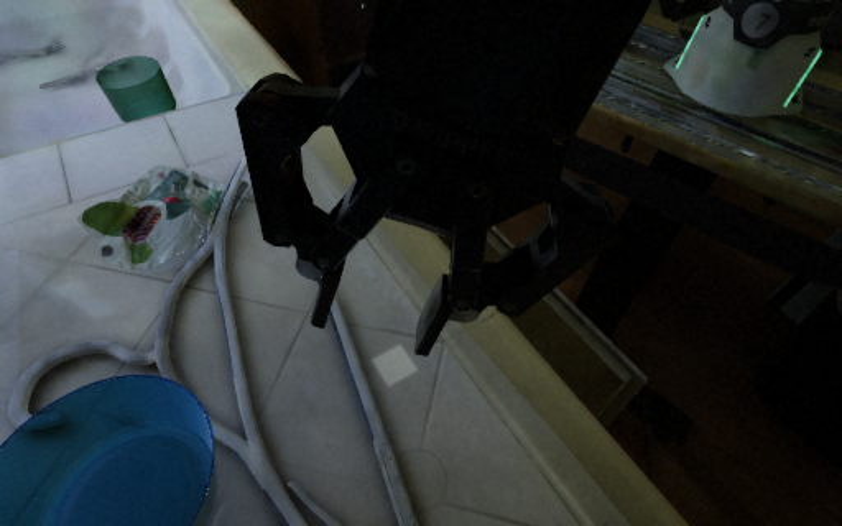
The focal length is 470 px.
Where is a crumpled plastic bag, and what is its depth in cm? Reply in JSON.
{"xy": [127, 235], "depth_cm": 37.3}
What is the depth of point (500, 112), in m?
0.124
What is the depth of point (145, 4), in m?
0.970
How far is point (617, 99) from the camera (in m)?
0.707
